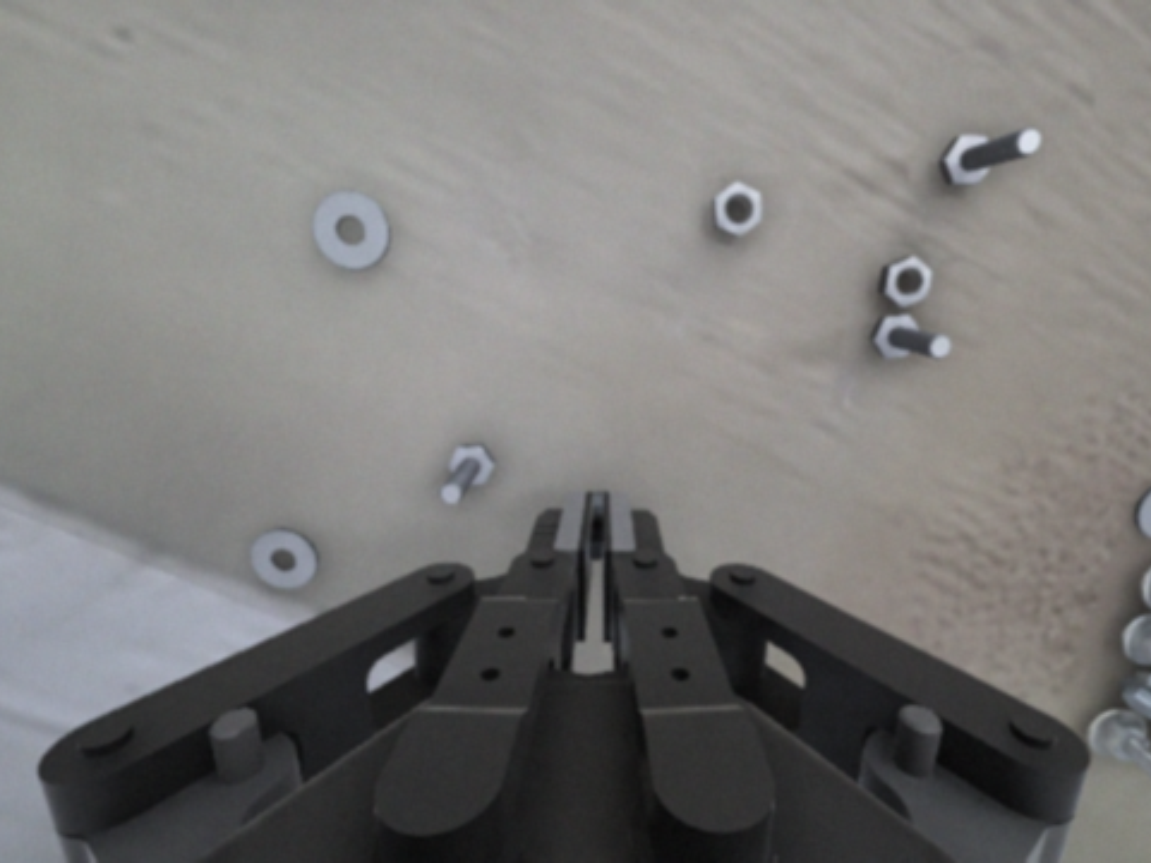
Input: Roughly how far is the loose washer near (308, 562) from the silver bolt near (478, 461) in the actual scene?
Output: 6.5 centimetres
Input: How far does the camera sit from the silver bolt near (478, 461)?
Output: 17.0 centimetres
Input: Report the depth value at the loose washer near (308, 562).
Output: 18.0 centimetres
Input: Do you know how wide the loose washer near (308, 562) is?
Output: 2.0 centimetres
